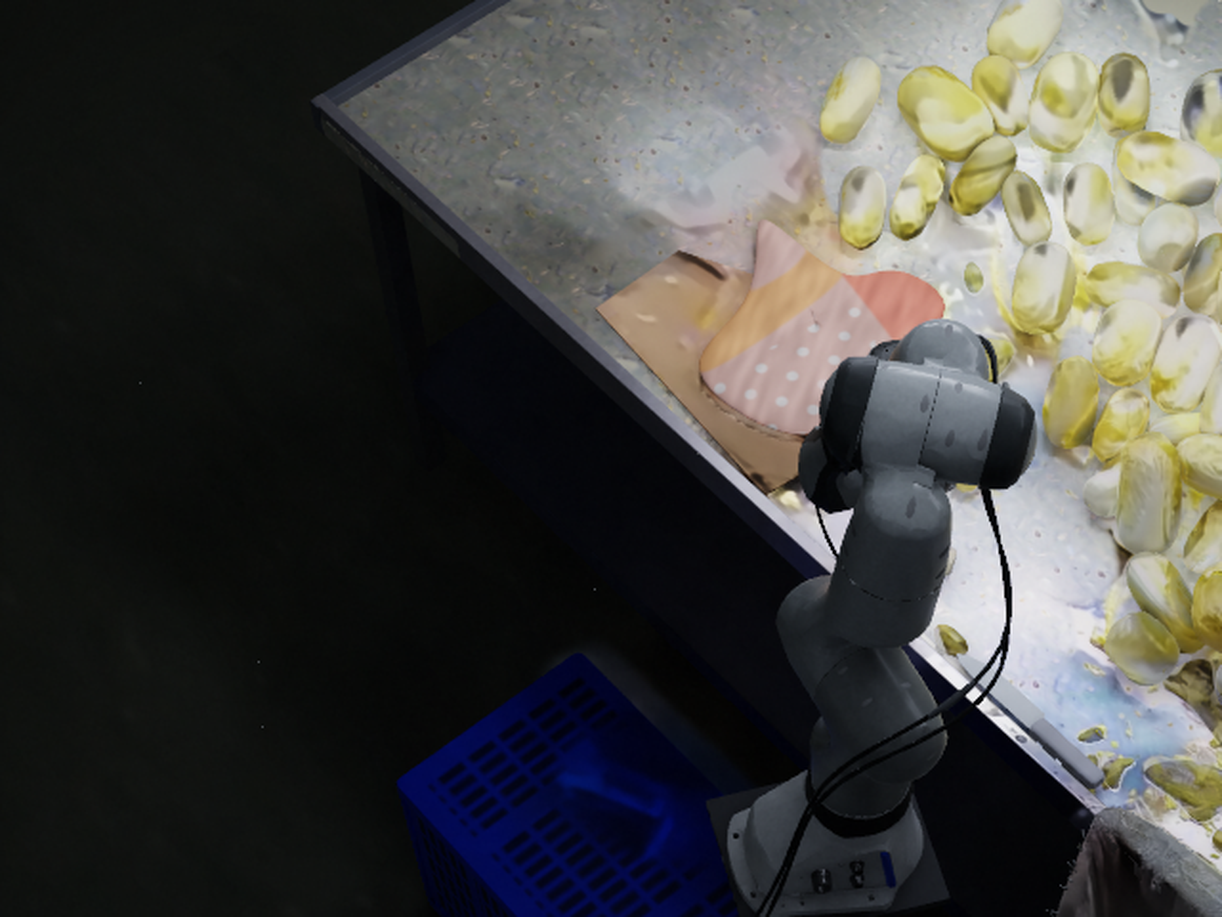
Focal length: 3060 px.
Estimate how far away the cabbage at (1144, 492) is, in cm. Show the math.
Real size: about 7.7 cm
Edge pixels: (1117, 492), (1181, 492)
Size in the image = 1181 - 1117 = 64 px
Distance from the camera = focal length * real size / size in the image = 3060 * 7.7 / 64 = 368.2 cm
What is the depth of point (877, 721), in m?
3.17
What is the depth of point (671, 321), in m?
4.03
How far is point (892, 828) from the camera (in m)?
3.41
